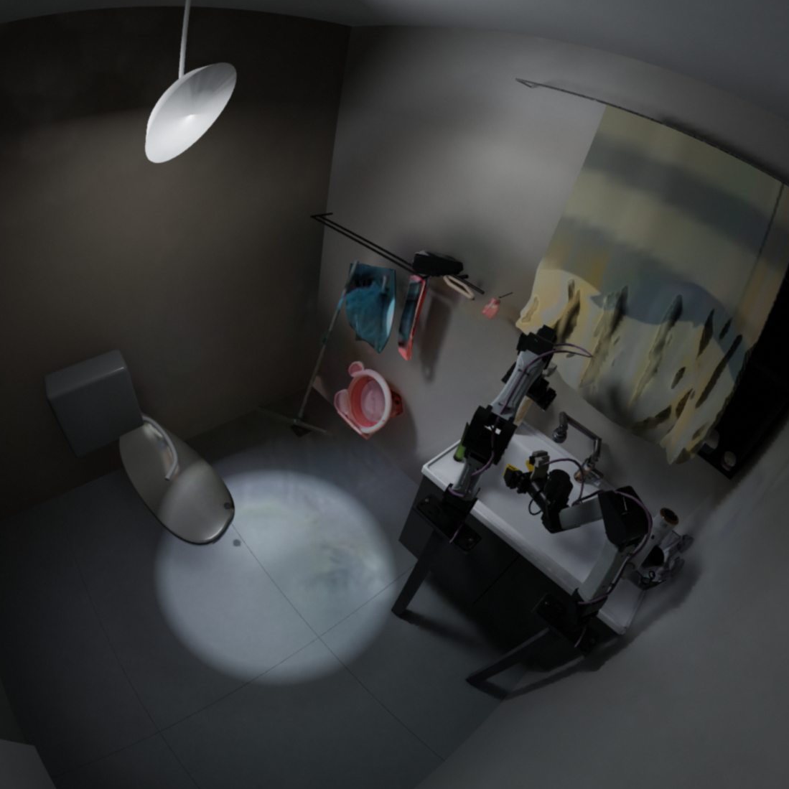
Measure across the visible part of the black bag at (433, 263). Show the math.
Physical size ≈ 19.4 cm
Edges: (412, 260), (462, 268)
Size in the image = sqrt((462 - 412)^2 + (268 - 260)^2) = 51 px
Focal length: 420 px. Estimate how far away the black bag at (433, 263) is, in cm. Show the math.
Depth = focal length * physical size / size in the image = 420 * 19.4 / 51 = 159.8 cm
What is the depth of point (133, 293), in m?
1.505
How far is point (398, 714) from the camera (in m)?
1.217
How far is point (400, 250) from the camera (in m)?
1.724
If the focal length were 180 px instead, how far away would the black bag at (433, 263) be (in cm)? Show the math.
Depth = focal length * physical size / size in the image = 180 * 19.4 / 51 = 68.5 cm
